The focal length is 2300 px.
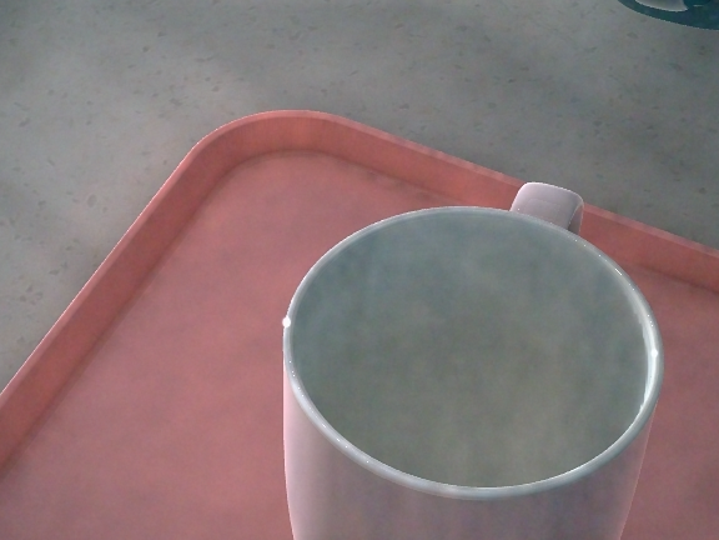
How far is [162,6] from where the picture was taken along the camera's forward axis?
718 millimetres

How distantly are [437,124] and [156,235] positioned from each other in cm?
10.0

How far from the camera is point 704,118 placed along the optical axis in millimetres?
694

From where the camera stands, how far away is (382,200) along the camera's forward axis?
65.9 cm

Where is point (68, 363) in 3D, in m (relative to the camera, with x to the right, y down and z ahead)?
(-0.077, 0.024, 0.607)

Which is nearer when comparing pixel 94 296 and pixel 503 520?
pixel 503 520

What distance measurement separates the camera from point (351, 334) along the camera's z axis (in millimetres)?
523

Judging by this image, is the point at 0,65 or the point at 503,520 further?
the point at 0,65

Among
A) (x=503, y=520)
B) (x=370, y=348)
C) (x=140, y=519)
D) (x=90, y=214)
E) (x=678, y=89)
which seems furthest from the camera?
(x=678, y=89)

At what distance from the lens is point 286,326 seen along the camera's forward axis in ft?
1.597

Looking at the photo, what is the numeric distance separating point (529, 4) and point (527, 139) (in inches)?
2.45

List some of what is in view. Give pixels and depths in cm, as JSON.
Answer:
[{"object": "pale pink mug", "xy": [502, 401], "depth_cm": 54.9}]

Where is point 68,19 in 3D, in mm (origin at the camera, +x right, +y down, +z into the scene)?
(-90, -77, 712)

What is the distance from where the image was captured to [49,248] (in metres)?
0.645

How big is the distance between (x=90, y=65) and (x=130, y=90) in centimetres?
1.7

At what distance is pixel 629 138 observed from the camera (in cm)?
68.7

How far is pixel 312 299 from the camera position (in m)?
0.498

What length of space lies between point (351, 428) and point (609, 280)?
0.077m
